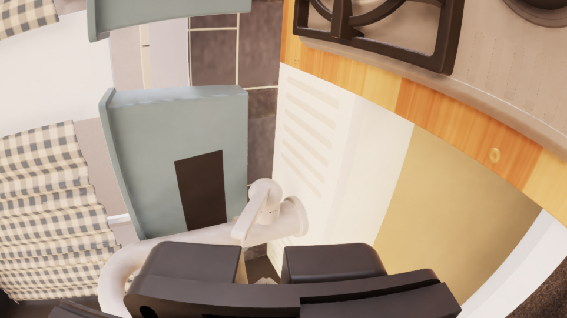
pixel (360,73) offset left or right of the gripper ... right by 0.06 m
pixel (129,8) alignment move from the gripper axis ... left by 0.10 m and up by 0.18 m
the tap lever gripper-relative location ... right by 0.01 m, up by 0.01 m and forward by 0.10 m
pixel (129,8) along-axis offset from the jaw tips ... 0.06 m
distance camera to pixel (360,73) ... 0.16 m
